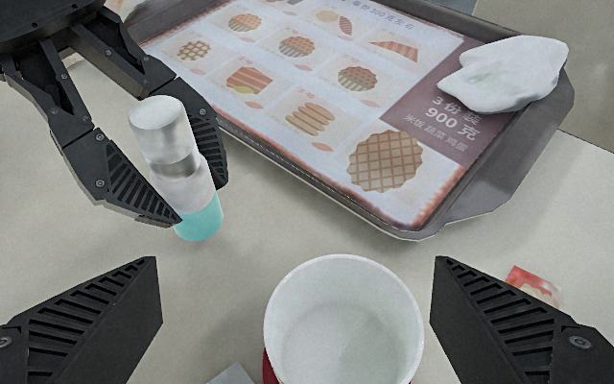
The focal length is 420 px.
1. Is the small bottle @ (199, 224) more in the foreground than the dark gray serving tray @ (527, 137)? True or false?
True
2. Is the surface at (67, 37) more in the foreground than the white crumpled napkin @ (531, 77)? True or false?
True
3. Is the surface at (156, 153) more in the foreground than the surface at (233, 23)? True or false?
True
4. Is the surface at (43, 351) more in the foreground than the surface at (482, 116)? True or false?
True
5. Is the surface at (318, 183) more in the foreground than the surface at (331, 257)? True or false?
False
